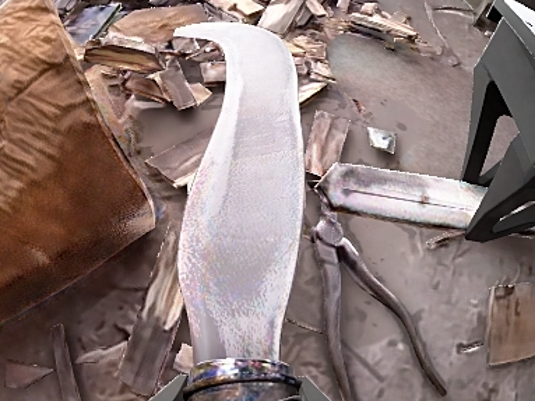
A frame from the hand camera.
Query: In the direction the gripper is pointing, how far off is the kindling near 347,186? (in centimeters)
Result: about 6.5 cm
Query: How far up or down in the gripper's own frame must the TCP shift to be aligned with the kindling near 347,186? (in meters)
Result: up 0.055 m
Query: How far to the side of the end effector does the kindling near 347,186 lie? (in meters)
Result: right 0.046 m
